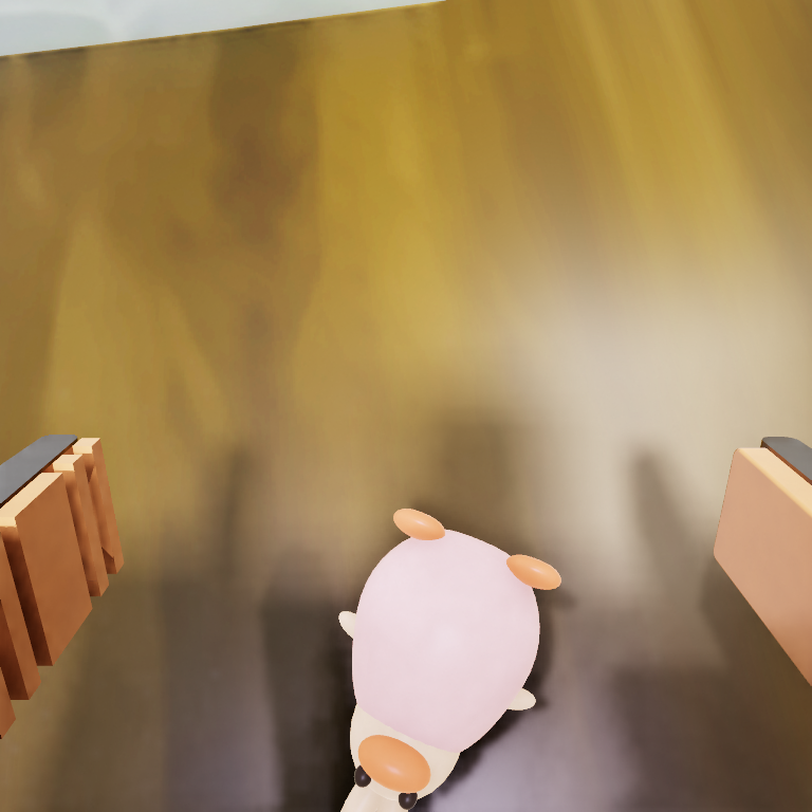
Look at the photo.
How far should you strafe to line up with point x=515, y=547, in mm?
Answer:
18 millimetres to the right
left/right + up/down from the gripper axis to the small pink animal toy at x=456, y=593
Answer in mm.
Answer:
5 millimetres to the right; 19 millimetres down
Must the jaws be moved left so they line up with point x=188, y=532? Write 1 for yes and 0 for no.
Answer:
1
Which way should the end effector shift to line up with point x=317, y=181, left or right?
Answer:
left
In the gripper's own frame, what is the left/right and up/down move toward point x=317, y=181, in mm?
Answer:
23 millimetres to the left; 30 millimetres up
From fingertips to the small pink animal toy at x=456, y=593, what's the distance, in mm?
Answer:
22 millimetres
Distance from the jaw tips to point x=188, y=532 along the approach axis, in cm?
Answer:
4.0 centimetres
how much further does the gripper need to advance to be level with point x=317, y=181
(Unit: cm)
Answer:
9.7 centimetres
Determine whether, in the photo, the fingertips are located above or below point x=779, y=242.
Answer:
below
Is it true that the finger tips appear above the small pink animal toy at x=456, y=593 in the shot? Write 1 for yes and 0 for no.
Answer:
1
